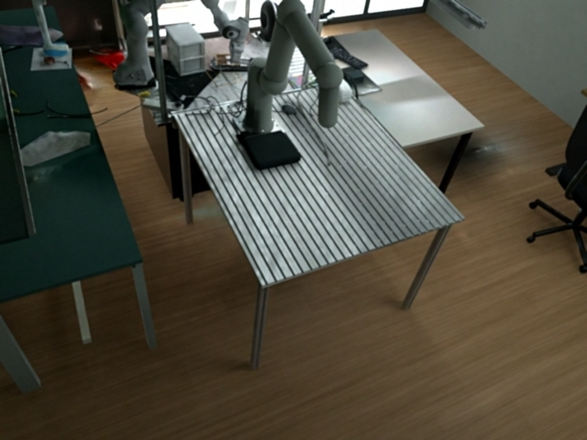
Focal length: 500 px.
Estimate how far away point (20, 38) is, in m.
3.063
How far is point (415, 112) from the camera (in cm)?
304.1
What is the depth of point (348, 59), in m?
3.332
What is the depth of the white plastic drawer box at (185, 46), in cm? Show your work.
Real size ≈ 31.1 cm
Opposite edges: (183, 23), (188, 74)
Apparent size = sqrt((188 - 183)^2 + (74 - 23)^2) = 51 px
Distance = focal length * real size / apparent size = 500 * 31.1 / 51 = 304.9 cm
